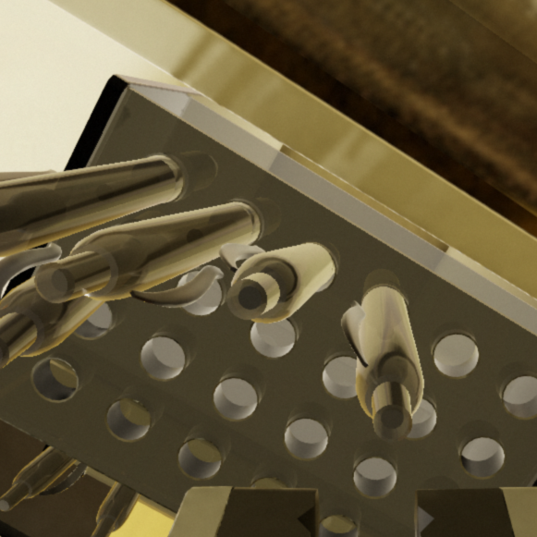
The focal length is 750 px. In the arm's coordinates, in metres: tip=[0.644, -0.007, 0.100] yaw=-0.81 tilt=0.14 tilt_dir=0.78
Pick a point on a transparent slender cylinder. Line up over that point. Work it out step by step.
Transparent slender cylinder: at (390, 402)
Spot straight below the gripper: (374, 311)
Offset right in the picture ≈ 0.003 m
Offset up in the picture ≈ 0.013 m, after correcting for the viewing angle (in raw pixels, the point is below the landing spot)
Picture right, in the arm's axes = (cos(yaw), sin(yaw)) = (cos(-0.81), sin(-0.81)) = (0.689, -0.724)
Picture up, in the arm's axes = (-sin(yaw), cos(yaw)) = (0.724, 0.689)
Move = offset right * picture right + offset up * picture up = 0.003 * (0.689, -0.724) + 0.013 * (0.724, 0.689) = (0.011, 0.007) m
New position = tip + move = (0.644, -0.007) + (0.011, 0.007) = (0.655, 0.000) m
Distance to move = sqrt(0.011^2 + 0.007^2) = 0.013 m
Lined up before the move (within 0.02 m)? 0.013 < 0.02, so yes
